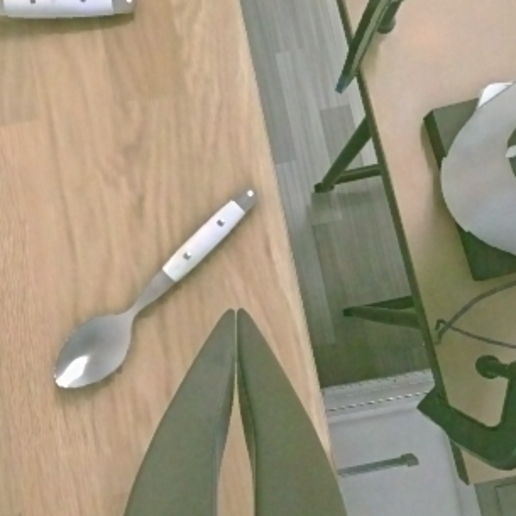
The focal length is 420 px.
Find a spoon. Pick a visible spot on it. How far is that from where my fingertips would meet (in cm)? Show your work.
Where the fingertips would meet: pixel (235, 327), depth ≈ 15.3 cm
Spoon: pixel (104, 347), depth ≈ 26.9 cm
Forward = object depth − fingertip depth = 26.9 − 15.3 = 11.6 cm
Right of the fingertips ≈ -8.4 cm
Down from the fingertips ≈ 3.2 cm
Total distance = √(forward² + right² + down²) = √(11.6² + (-8.4)² + 3.2²) = 14.7 cm
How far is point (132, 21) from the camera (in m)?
0.289
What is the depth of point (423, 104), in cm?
42.7
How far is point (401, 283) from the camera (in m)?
1.170
